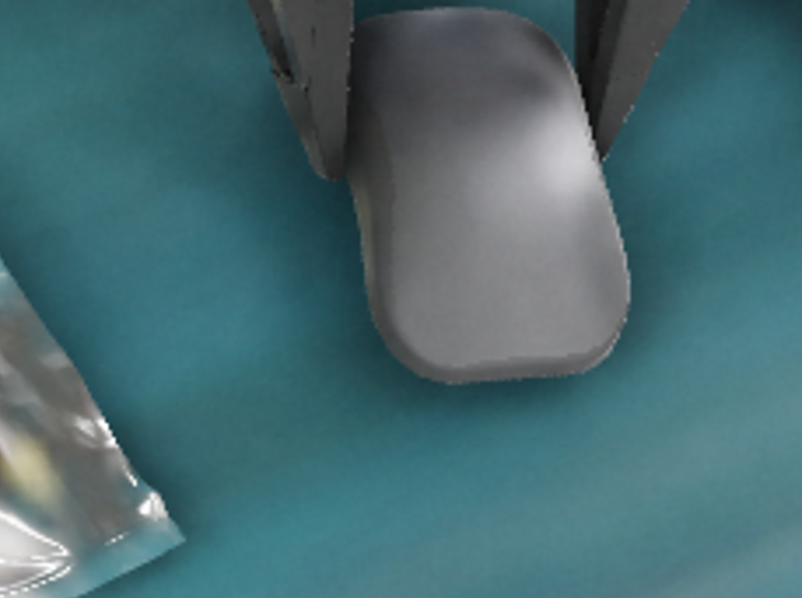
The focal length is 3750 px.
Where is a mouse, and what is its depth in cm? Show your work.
Position in the image: (499, 117)
Opposite edges: (358, 216), (601, 171)
Apparent size = sqrt((601 - 358)^2 + (216 - 171)^2) = 247 px
Physical size ≈ 6.0 cm
Distance from the camera = focal length * physical size / apparent size = 3750 * 6.0 / 247 = 91.1 cm
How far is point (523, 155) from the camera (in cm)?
89.7
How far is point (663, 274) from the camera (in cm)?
93.5
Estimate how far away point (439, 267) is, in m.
0.891
